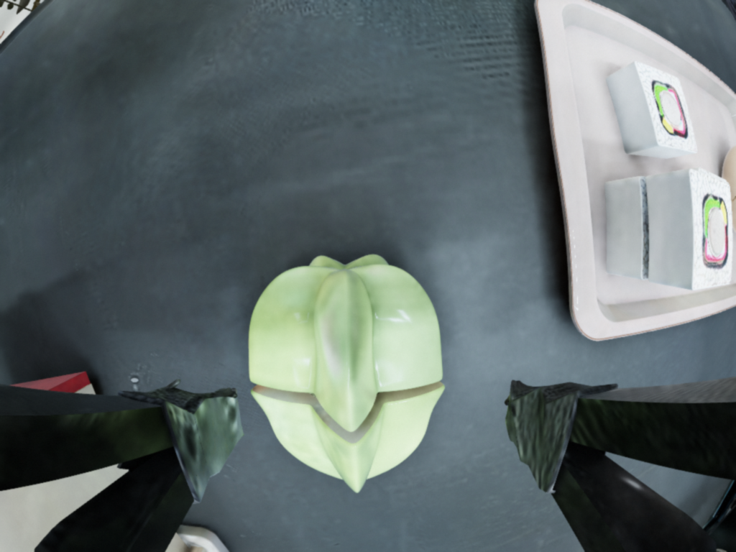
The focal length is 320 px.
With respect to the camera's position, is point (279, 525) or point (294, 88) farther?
point (279, 525)

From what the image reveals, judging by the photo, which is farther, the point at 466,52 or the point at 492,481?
the point at 492,481

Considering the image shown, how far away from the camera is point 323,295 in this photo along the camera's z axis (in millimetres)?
66

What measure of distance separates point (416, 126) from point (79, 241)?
145 millimetres

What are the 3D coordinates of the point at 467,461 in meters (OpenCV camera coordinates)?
(0.042, 0.079, 0.114)

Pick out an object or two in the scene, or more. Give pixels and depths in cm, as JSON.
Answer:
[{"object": "green star fruit", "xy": [336, 309], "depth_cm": 6.1}, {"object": "toy sushi roll", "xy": [689, 206], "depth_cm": 5.8}, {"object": "sushi slice", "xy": [659, 103], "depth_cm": 7.5}]

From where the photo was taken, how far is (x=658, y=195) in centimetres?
7.1

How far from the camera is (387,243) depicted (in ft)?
0.333

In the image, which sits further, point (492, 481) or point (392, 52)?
point (492, 481)

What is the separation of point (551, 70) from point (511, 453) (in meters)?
0.155

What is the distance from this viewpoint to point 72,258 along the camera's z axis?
9.7 centimetres

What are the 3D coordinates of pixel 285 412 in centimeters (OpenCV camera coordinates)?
(-2.1, 3.5, 7.3)

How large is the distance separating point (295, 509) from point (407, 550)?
0.217ft

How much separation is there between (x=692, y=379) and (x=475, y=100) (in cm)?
21.4

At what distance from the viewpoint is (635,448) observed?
3.0 cm

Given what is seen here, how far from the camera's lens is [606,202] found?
98 mm

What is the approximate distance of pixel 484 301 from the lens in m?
0.105

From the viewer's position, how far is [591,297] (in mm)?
94
